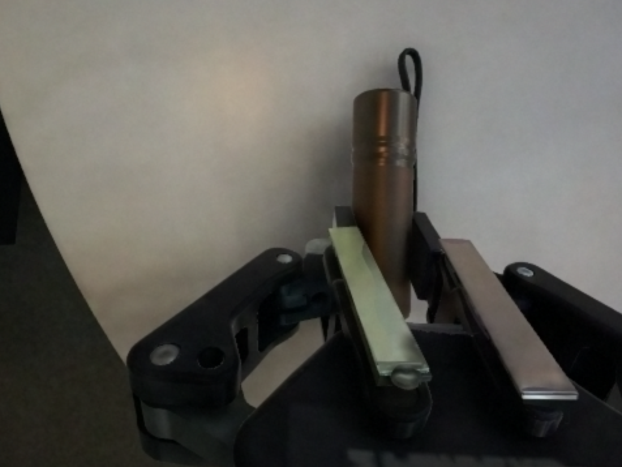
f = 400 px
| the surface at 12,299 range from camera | 0.92 meters |
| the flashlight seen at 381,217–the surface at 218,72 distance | 0.11 meters |
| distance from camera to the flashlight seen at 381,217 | 0.15 meters |
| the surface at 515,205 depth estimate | 0.19 meters |
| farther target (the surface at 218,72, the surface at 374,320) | the surface at 218,72 |
